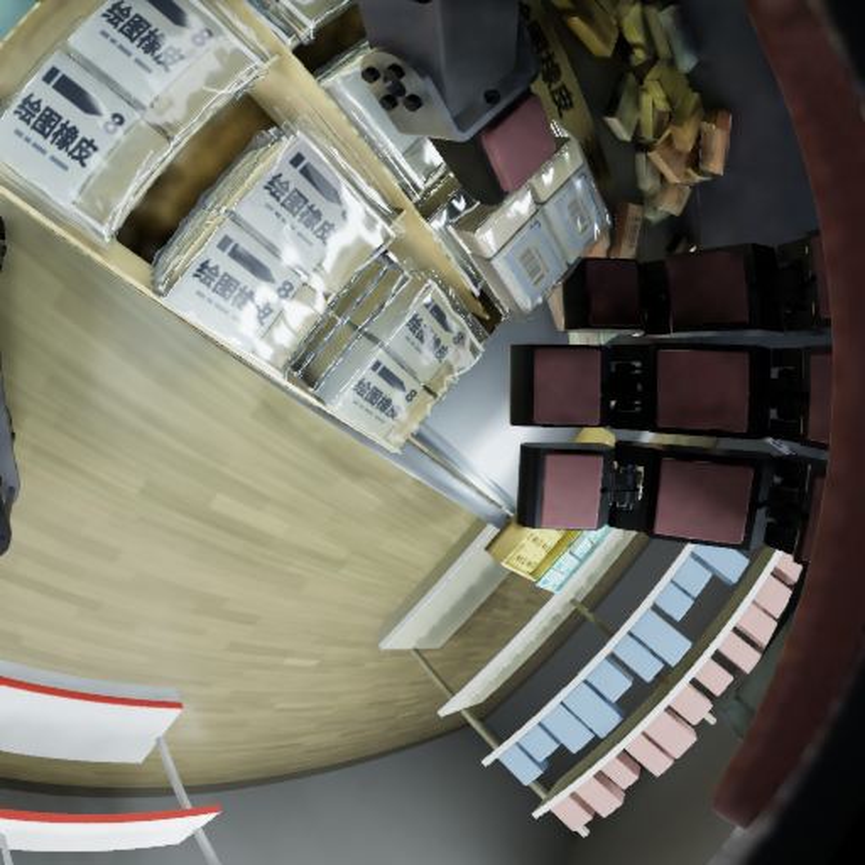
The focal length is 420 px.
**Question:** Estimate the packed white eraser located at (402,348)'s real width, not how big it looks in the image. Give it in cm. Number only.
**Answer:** 5.5

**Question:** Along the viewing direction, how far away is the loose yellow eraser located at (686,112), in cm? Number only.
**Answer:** 17.3

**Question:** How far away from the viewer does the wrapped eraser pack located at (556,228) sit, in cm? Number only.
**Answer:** 11.6

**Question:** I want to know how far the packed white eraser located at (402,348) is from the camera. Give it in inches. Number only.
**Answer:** 5.1

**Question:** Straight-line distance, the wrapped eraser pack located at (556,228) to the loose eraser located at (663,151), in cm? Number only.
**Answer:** 17.9

